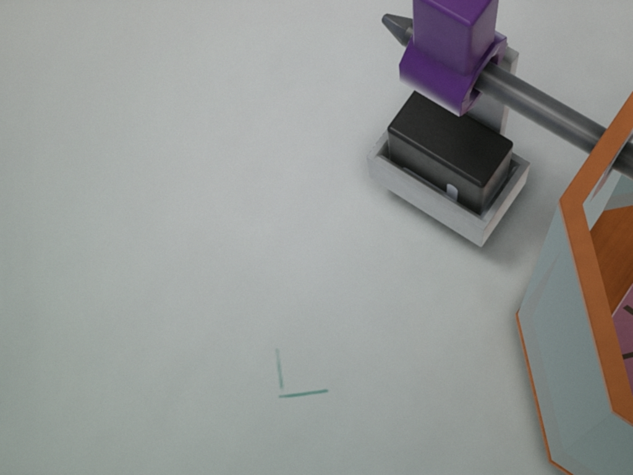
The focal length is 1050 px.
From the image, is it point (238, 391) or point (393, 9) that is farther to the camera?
point (393, 9)

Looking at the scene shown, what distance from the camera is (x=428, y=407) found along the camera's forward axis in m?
0.294

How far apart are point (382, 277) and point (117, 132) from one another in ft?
0.313

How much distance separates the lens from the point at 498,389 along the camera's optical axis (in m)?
0.294

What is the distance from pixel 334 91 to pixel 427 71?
4.17 inches

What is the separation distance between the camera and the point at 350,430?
0.966ft

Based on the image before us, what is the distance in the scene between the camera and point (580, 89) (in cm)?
31.7

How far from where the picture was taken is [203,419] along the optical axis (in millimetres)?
300

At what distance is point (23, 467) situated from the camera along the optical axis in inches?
11.84

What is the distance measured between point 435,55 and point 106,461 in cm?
15.5

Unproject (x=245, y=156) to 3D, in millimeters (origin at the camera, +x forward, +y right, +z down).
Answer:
(322, -22, -25)

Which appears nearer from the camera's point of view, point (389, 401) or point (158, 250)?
point (389, 401)

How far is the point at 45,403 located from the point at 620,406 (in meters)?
0.179

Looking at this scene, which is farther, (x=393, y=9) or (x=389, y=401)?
(x=393, y=9)

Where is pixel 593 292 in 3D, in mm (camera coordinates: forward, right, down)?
(194, 51, 10)

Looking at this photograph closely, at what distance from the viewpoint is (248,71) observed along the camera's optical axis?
330mm

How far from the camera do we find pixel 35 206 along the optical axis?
1.064 feet

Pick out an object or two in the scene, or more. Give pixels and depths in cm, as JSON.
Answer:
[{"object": "rod", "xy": [577, 129], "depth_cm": 21.6}]
